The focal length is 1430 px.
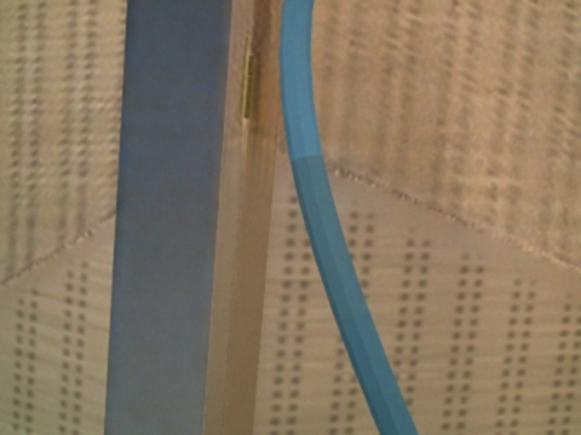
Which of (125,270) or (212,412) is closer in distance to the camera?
(125,270)

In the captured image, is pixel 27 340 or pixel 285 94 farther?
pixel 27 340

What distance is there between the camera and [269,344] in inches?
54.74

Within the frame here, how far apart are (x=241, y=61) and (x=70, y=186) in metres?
0.246

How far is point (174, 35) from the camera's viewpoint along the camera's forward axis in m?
0.681

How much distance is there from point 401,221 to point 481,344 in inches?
6.53

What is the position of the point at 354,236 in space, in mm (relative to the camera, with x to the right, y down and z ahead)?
(62, 18, 1391)

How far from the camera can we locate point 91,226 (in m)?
1.445

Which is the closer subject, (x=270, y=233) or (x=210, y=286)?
(x=210, y=286)

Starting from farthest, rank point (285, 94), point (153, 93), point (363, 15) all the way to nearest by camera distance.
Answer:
point (363, 15) → point (153, 93) → point (285, 94)

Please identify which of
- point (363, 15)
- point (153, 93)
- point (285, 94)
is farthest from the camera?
point (363, 15)

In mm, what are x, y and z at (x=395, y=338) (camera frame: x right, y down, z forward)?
(105, 122, 1432)

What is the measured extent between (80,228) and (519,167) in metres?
0.446

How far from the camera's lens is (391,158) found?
4.541 feet

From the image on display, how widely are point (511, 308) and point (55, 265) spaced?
47.0 cm

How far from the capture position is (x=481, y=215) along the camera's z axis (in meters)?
1.431

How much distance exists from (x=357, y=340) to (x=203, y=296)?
36.8cm

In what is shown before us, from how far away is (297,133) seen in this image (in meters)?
0.349

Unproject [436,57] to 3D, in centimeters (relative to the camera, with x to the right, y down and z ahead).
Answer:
(14.0, -15.4, 137.4)

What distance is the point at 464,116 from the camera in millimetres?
1399

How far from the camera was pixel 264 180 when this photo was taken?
134.8 cm

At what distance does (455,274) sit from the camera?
1437 millimetres

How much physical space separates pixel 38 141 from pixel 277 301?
0.995 ft
